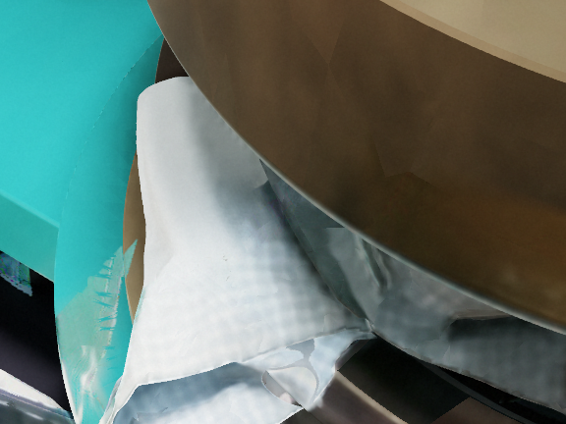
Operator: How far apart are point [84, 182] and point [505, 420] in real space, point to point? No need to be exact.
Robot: 25 centimetres
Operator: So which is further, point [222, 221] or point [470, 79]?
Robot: point [222, 221]
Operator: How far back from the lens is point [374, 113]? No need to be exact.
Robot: 48 centimetres
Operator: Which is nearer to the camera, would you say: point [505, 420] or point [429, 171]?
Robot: point [429, 171]
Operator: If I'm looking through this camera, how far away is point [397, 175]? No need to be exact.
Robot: 49 centimetres
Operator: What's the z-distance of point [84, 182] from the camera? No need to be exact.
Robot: 78 centimetres
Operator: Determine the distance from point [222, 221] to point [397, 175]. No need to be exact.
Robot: 15 centimetres
